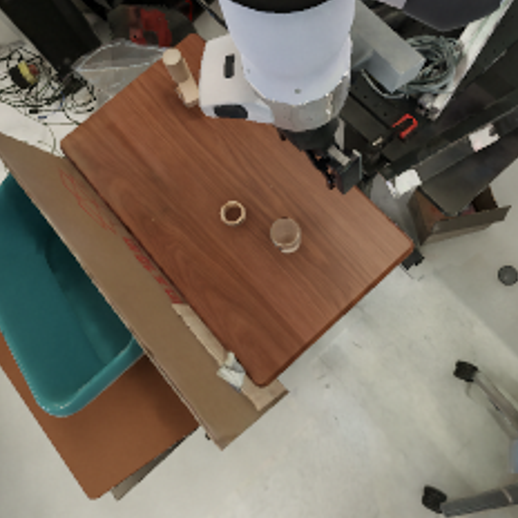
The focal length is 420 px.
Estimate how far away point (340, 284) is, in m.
0.69
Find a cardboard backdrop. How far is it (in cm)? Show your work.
Position in the image: (148, 304)
Opposite edges: (10, 136), (255, 421)
Span in pixels = √((255 − 10)² + (421 − 136)²) = 376 px
Real span ≈ 60.7 cm
Depth = focal length × real span / span in pixels = 420 × 60.7 / 376 = 67.8 cm
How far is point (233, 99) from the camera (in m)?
0.35
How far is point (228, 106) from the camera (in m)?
0.35
